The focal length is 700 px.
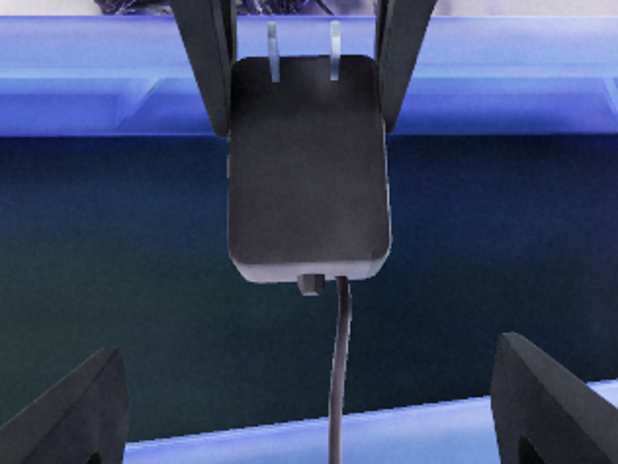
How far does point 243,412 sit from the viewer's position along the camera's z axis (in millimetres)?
304

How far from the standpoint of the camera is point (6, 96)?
1.036 feet

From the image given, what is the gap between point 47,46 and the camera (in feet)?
0.799

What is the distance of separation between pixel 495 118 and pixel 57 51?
0.185 meters

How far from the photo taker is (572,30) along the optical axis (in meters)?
0.243

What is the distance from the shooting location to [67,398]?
0.093 metres

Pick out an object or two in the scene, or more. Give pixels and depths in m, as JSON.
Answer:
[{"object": "adapter", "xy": [286, 128], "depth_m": 0.148}]

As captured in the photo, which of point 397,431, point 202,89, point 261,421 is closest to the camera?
point 202,89

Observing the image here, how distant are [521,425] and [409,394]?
0.695 ft

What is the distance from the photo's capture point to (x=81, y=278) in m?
0.316

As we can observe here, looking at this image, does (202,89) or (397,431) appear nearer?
(202,89)

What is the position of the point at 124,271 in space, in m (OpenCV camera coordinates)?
(-0.081, 0.016, 0.317)

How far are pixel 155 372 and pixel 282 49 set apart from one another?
0.149m

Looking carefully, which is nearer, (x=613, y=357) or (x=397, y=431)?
(x=397, y=431)

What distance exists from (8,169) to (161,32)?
0.125 m

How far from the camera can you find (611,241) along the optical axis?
31.7 cm

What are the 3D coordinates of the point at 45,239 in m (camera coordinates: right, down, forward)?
(-0.116, 0.003, 0.320)

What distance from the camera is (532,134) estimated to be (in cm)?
31.5
